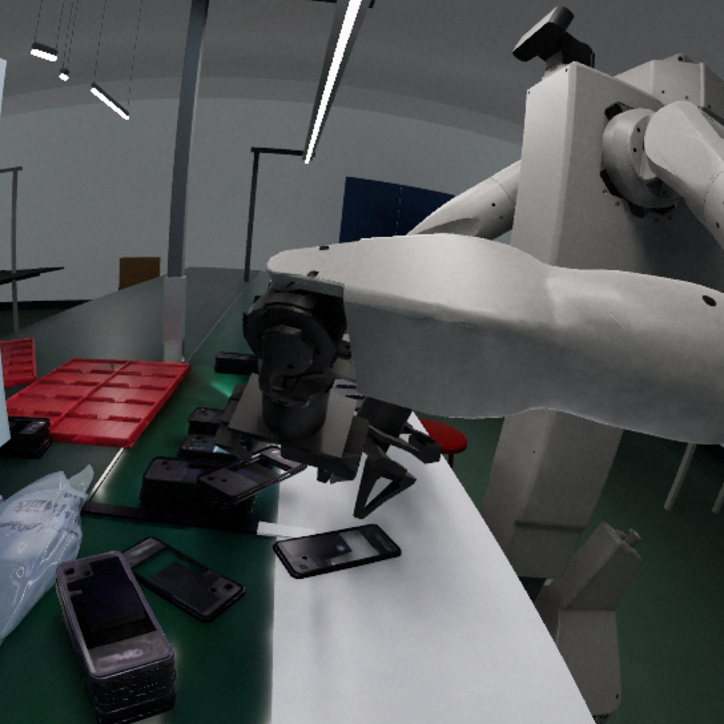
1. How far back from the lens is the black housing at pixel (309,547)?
Approx. 0.576 meters.
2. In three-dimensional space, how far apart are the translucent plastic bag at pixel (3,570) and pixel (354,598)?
Approx. 0.396 meters.
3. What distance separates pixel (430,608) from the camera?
Approx. 0.506 meters.
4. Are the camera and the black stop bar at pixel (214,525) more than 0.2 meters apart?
Yes.
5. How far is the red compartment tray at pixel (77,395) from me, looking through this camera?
Approx. 0.948 meters.
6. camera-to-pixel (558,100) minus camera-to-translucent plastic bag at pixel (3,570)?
Approx. 0.291 meters.
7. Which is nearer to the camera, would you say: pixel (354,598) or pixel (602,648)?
Pixel (354,598).
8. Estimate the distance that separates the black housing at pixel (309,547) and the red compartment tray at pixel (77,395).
Approx. 0.688 meters.
